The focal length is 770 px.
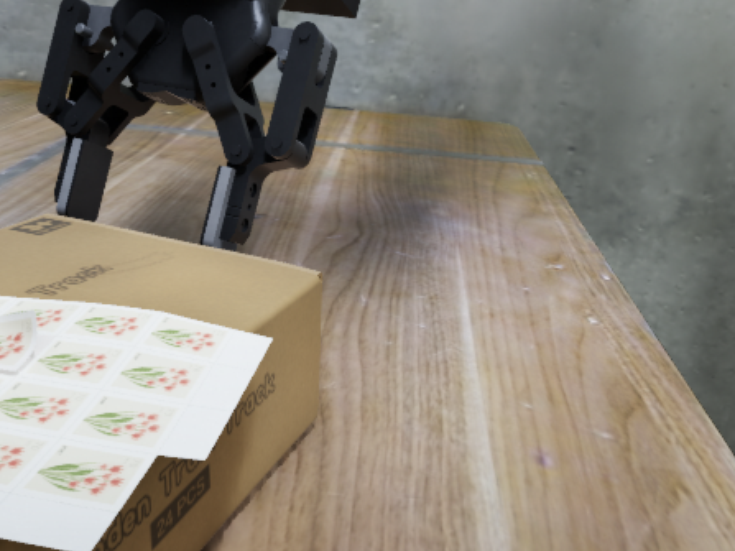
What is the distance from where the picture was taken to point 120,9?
1.158 feet

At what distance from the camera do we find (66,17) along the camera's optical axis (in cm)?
36.1

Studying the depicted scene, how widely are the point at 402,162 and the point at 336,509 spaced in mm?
543

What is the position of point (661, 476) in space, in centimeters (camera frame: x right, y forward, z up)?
(12.2, 32.2, -8.3)

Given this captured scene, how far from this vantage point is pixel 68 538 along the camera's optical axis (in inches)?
6.26

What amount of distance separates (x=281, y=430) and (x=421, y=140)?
63.7 centimetres

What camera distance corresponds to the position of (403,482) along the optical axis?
0.994 feet

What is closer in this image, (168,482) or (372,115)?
(168,482)

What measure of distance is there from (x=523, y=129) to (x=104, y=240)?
31.81 inches

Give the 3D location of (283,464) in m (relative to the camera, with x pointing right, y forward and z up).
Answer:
(-0.033, 0.307, -0.075)

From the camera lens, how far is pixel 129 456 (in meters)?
0.187

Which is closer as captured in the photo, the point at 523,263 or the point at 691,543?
the point at 691,543

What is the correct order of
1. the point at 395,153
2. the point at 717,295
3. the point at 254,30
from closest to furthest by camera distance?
1. the point at 254,30
2. the point at 395,153
3. the point at 717,295

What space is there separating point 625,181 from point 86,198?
85.7 cm

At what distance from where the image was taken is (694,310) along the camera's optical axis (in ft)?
3.683

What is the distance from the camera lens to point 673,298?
111.8 cm

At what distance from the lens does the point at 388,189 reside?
0.686 meters

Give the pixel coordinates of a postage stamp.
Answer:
[4,336]
